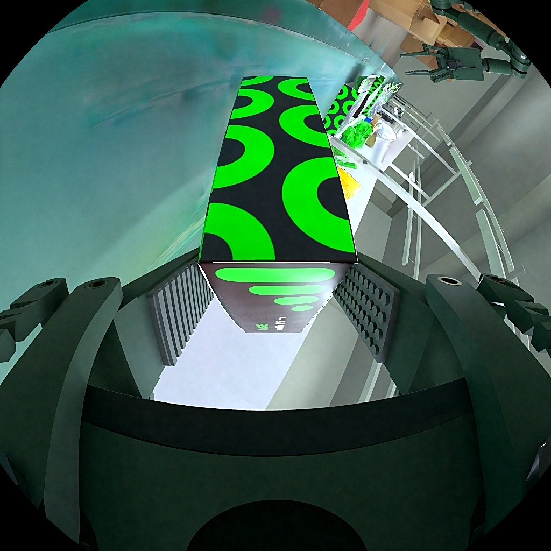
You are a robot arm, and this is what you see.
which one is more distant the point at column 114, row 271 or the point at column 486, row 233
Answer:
point at column 486, row 233
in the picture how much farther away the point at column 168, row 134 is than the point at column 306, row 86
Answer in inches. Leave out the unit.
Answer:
1.4
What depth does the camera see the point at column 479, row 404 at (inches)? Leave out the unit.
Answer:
0.5
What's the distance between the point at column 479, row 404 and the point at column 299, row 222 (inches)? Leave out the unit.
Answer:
3.0
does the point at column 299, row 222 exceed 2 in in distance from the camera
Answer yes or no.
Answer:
yes
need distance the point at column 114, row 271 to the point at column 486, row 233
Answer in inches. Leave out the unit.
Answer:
55.8
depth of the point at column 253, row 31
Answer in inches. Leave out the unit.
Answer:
5.2
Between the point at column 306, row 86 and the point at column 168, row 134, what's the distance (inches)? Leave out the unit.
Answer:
5.1
